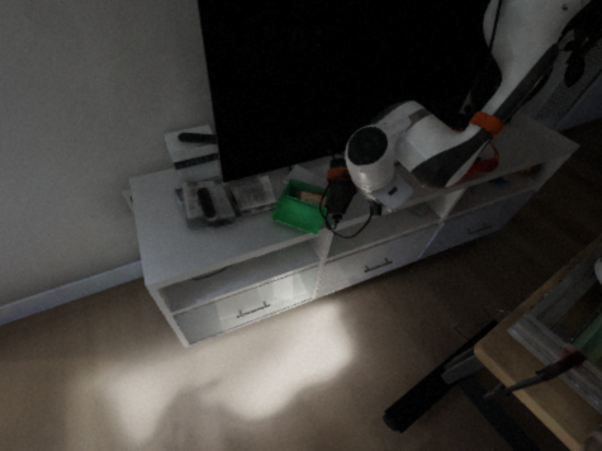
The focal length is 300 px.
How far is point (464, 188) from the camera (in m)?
1.052
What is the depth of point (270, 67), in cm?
76.2
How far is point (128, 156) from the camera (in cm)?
101.9
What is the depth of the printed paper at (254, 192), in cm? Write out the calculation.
Physical size: about 12.3 cm
Opposite edges: (236, 197), (272, 188)
Size in the image = sqrt((272 - 236)^2 + (197 - 188)^2) = 37 px
Distance from the camera = focal length * physical size / size in the image = 300 * 12.3 / 37 = 99.7 cm
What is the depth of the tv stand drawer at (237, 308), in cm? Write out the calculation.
Physical size: about 52.6 cm
Opposite edges: (181, 329), (315, 279)
Size in the image = sqrt((315 - 181)^2 + (329 - 279)^2) = 143 px
Distance from the camera = focal length * physical size / size in the image = 300 * 52.6 / 143 = 110.3 cm
